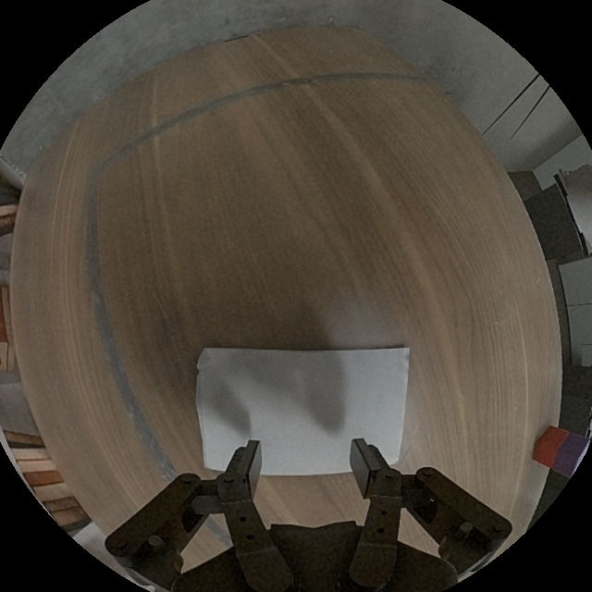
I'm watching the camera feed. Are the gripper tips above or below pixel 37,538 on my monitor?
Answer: Above.
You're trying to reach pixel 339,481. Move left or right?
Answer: Right.
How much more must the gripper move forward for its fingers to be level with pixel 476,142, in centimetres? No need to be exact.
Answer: 3 cm.
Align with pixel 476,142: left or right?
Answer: Right.
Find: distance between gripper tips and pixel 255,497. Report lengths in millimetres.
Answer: 82 mm.
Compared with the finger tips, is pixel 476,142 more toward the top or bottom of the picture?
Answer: Top.
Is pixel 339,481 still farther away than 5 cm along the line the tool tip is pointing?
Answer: No.
